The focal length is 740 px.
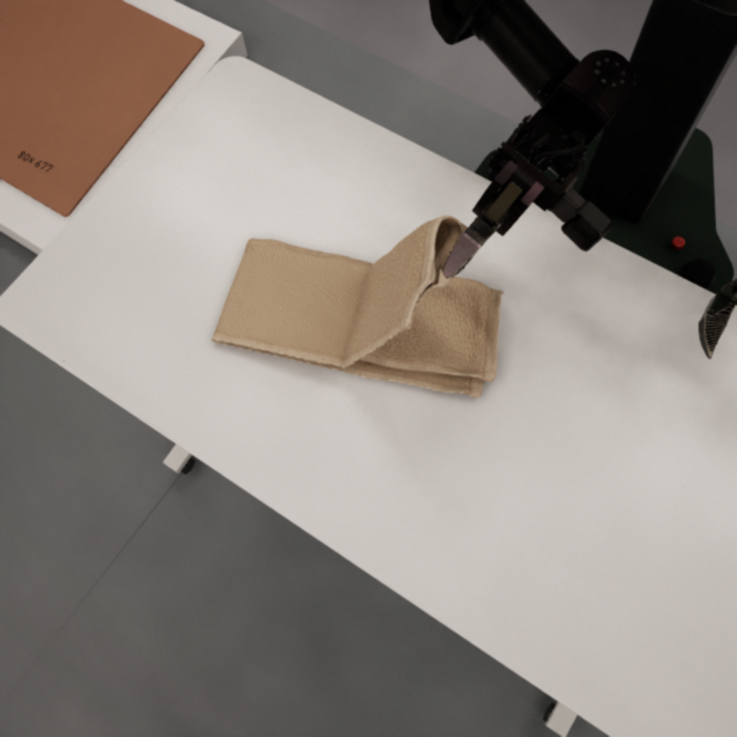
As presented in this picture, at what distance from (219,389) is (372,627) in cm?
86.5

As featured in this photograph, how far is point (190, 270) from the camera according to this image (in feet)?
3.66

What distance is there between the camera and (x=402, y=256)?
37.17 inches

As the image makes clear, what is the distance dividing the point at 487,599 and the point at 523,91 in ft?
5.62

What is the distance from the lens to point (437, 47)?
7.436 feet

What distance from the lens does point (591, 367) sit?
1.03 metres

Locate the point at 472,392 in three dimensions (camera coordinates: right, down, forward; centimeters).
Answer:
(14.1, 3.3, 100.7)

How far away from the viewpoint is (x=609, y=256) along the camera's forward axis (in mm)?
1098

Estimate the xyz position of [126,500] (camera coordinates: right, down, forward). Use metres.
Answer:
(-0.587, 0.319, 1.795)

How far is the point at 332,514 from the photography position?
0.97 meters

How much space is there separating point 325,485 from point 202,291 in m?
0.35

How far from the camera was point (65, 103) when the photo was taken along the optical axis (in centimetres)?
211.0

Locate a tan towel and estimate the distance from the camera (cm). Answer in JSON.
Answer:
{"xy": [368, 321], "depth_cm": 98.0}

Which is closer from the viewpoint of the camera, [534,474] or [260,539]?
[534,474]

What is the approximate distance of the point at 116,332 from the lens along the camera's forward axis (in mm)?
1080

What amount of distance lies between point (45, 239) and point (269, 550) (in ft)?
3.32

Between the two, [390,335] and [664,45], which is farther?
[664,45]

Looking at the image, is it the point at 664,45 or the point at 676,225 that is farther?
the point at 676,225
